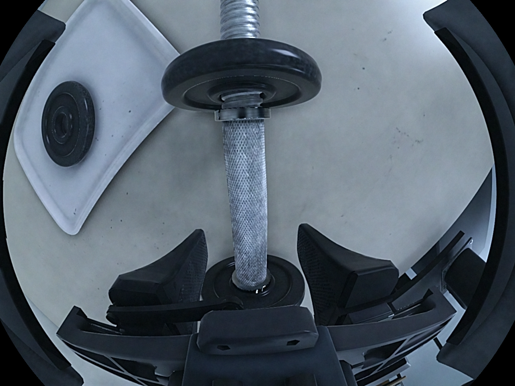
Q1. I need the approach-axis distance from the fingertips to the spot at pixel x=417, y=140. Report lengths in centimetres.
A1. 6.1 cm

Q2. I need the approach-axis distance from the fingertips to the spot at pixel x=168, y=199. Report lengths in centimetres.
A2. 6.3 cm

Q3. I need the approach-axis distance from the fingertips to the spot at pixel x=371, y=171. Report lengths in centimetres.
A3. 6.2 cm

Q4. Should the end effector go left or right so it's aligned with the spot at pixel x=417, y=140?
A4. right

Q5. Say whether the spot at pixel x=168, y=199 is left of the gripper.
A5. yep

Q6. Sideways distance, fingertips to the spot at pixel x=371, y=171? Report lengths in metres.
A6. 0.124 m to the right

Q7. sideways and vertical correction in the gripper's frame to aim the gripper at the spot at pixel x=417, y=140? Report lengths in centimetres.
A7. 18.9 cm to the right / 7.0 cm up

